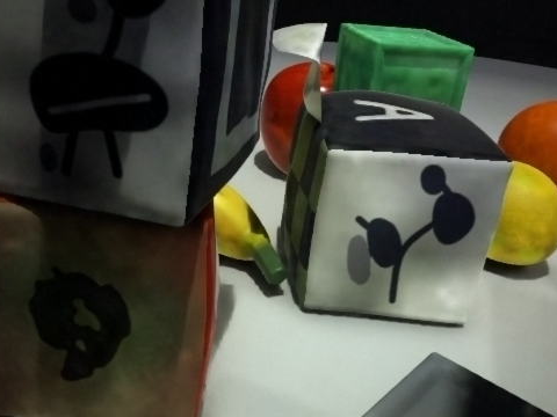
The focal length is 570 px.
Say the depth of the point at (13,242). Roughly 15.3 centimeters.
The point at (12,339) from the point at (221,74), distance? Roughly 10.2 centimeters.
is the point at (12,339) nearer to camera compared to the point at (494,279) Yes.
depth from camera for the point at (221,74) Roughly 13.6 centimeters.
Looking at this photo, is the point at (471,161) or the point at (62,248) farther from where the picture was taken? The point at (471,161).
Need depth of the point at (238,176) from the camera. Roughly 38.8 centimeters.
